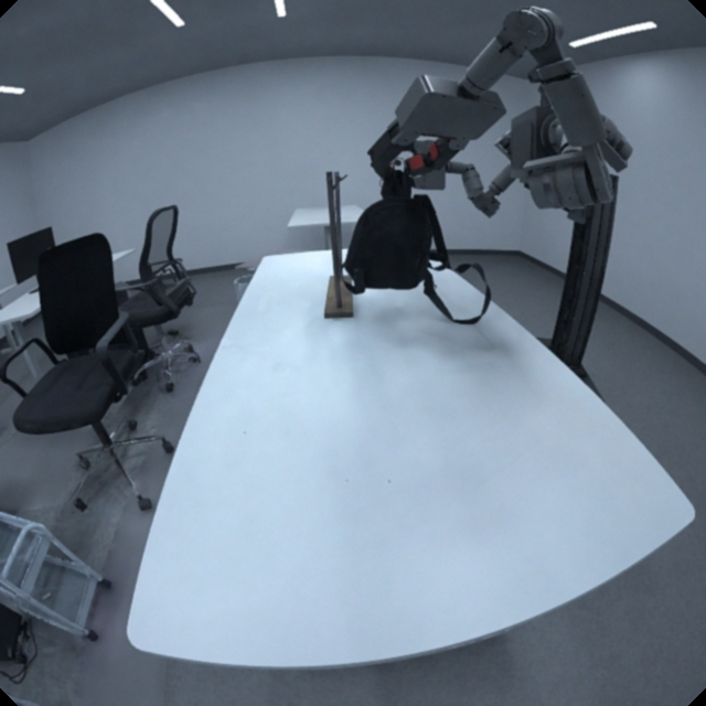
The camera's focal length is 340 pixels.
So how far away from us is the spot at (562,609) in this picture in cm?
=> approx. 72.9 centimetres
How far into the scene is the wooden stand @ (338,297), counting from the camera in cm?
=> approx. 90.1 centimetres
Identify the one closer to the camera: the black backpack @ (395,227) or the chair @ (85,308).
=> the black backpack
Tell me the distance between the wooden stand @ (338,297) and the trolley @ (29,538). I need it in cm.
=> approx. 129.3 centimetres
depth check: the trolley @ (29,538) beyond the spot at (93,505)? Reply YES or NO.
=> NO
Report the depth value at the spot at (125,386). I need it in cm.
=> approx. 106.0 centimetres
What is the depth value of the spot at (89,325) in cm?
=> approx. 116.0 centimetres
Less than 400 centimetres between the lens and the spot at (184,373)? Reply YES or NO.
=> YES
